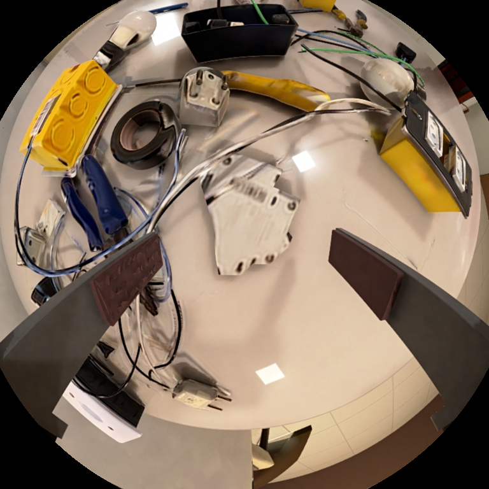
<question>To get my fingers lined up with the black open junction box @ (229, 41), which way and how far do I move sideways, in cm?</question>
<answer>Just about 1.5 cm to the left.</answer>
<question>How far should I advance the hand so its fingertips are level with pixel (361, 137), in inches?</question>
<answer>I'd say 2.7 in.</answer>
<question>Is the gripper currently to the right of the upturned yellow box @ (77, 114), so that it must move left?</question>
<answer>Yes</answer>
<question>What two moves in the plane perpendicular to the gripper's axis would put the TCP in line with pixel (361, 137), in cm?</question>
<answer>Aligning the claw with pixel (361, 137) in gripper coordinates takes 11.1 cm to the right and 8.6 cm up.</answer>
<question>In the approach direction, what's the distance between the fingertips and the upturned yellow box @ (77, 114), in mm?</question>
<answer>About 38 mm, forward only.</answer>
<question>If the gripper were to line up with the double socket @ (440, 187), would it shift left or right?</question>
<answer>I'd say right.</answer>
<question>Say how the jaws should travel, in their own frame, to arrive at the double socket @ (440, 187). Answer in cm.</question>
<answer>Go 17.6 cm to the right, 5.0 cm up and 1.7 cm forward.</answer>
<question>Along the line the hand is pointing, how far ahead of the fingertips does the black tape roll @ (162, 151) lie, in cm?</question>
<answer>Around 4.9 cm forward.</answer>
